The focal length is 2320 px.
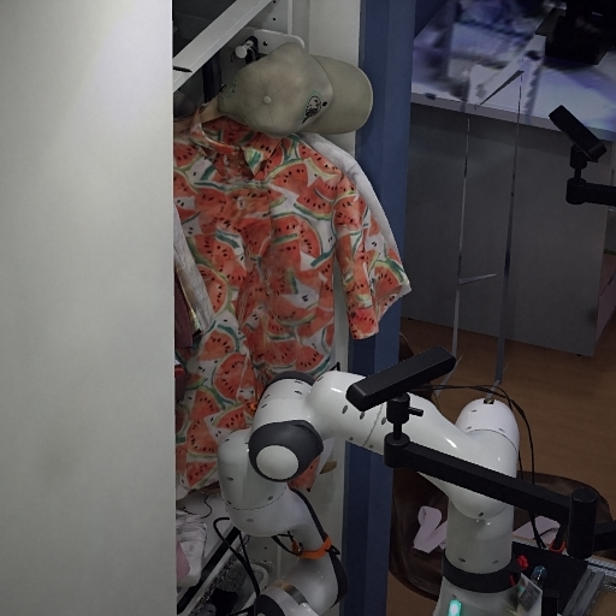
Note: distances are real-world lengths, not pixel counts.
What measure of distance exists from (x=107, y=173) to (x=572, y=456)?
3042 mm

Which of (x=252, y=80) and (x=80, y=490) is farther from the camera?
(x=252, y=80)

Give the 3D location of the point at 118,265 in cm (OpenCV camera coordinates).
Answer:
(-26.4, -5.9, 323.7)

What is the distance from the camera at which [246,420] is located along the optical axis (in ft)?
13.731

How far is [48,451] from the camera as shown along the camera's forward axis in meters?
3.150

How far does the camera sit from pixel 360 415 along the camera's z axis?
3.724 m

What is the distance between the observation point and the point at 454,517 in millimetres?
3830

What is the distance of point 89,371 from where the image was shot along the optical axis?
10.570ft

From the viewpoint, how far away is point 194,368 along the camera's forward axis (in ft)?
13.492

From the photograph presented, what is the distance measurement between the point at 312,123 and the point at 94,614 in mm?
977

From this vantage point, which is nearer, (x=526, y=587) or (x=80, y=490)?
(x=80, y=490)

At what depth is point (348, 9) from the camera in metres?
3.921

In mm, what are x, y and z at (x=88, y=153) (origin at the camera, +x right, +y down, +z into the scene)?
(-289, -204, 3063)

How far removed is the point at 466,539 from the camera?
3816 millimetres

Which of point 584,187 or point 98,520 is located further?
point 584,187

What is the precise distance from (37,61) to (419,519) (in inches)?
89.12

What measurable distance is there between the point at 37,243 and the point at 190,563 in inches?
47.06
